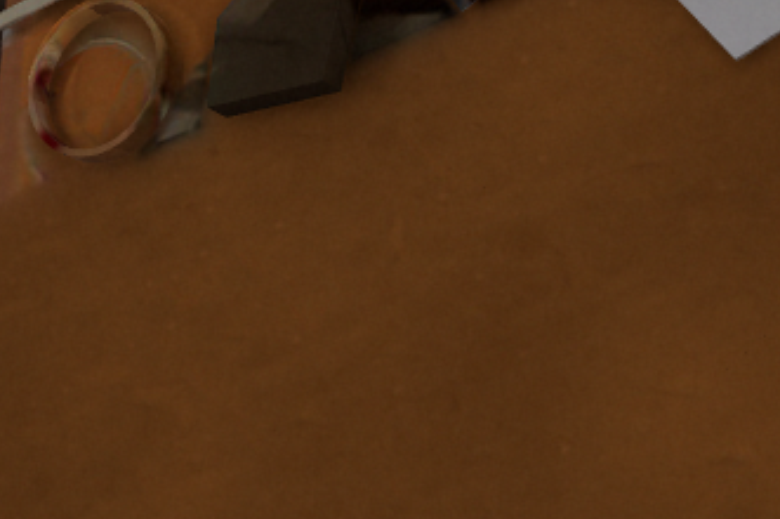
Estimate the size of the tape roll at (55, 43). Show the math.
True size ≈ 9.0 cm
Edges: (58, 153), (145, 8)
Size in pixels = √((145 − 58)² + (153 − 8)²) = 169 px
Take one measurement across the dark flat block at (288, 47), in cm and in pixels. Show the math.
True size ≈ 7.3 cm
Edges: (212, 57), (350, 39)
Size in pixels = √((350 − 212)² + (57 − 39)²) = 139 px
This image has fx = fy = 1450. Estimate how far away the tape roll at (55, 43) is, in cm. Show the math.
Distance = focal length × true size ÷ size in pixels = 1450 × 9.0 ÷ 169 = 77.2 cm
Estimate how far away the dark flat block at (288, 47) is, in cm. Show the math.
Distance = focal length × true size ÷ size in pixels = 1450 × 7.3 ÷ 139 = 76.2 cm
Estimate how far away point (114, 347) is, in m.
0.74
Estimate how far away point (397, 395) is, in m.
0.66
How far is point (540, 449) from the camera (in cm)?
62.6
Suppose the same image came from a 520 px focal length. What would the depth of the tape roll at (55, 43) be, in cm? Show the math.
Distance = focal length × true size ÷ size in pixels = 520 × 9.0 ÷ 169 = 27.7 cm
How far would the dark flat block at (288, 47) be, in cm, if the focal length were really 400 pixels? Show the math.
Distance = focal length × true size ÷ size in pixels = 400 × 7.3 ÷ 139 = 21.0 cm
